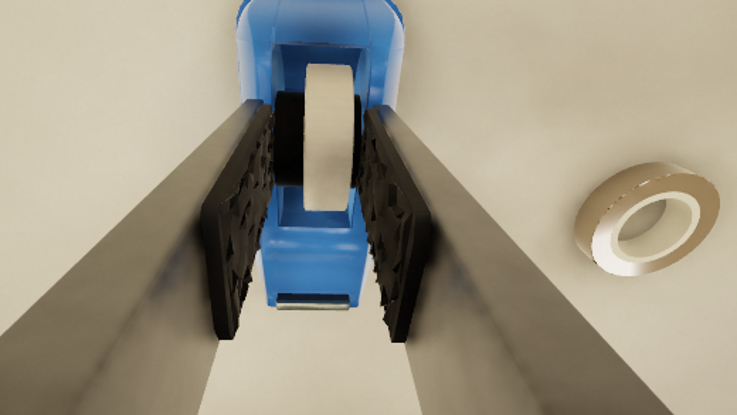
### I need the length of the white tape roll at (x=321, y=148). Use a full sentence.
At its longest, the white tape roll at (x=321, y=148) measures roughly 38 millimetres.

### Looking at the white tape roll at (x=321, y=148), how wide is it? Use a full sentence.
The width across the white tape roll at (x=321, y=148) works out to 12 millimetres.

### what is distance of the tan tape roll at (x=597, y=225) to the camera
Use a full sentence.
The camera is separated from the tan tape roll at (x=597, y=225) by 149 millimetres.

### How far away from the viewer does the white tape roll at (x=321, y=148) sit? Use a full sentence.
In this image, the depth of the white tape roll at (x=321, y=148) is roughly 83 millimetres.

